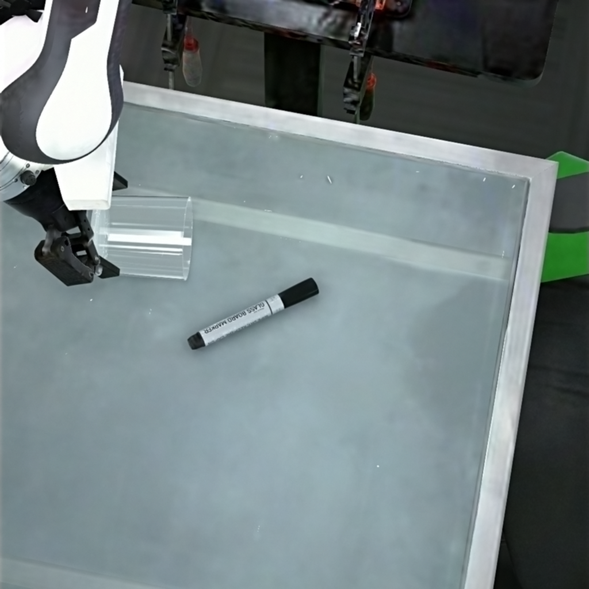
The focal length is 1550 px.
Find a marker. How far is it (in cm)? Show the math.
Location: (199, 339)
Opposite edges: (189, 344), (281, 301)
Size in pixels = √((281 − 189)² + (344 − 301)²) = 102 px
Actual size ≈ 9.9 cm
Distance from the camera = focal length × actual size / size in pixels = 1550 × 9.9 / 102 = 150.4 cm
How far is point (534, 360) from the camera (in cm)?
210.8
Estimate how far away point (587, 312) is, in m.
2.141
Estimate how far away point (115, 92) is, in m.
1.202
